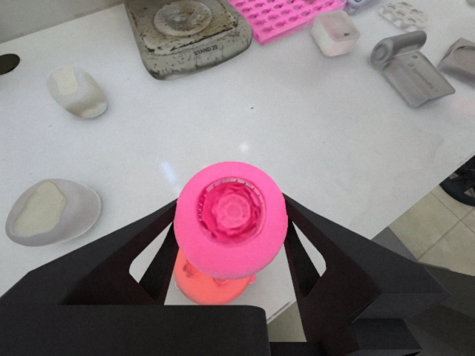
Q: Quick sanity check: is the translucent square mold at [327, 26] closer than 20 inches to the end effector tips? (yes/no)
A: yes
